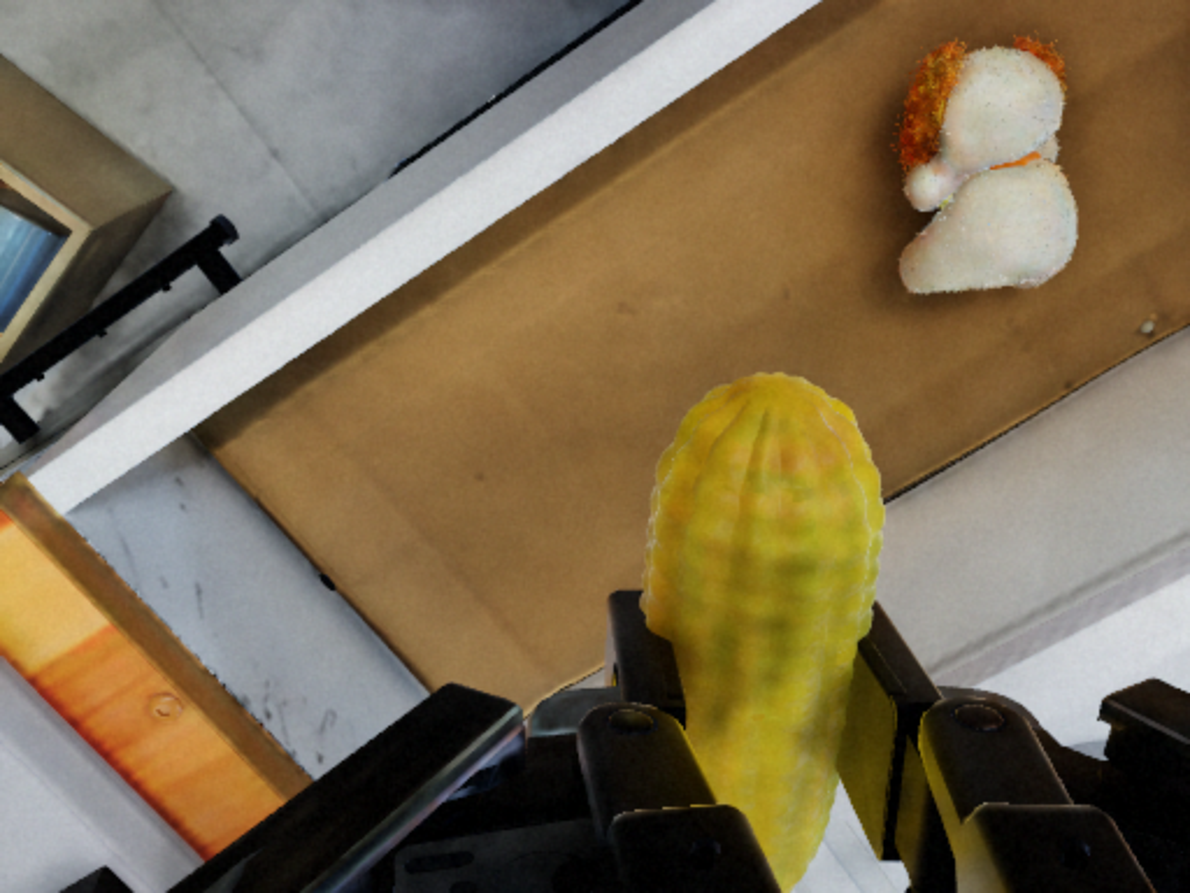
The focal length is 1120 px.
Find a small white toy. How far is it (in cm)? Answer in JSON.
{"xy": [1012, 110], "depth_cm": 26.6}
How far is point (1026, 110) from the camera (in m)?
0.266
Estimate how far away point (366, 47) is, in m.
0.736
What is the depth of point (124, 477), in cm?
28.5
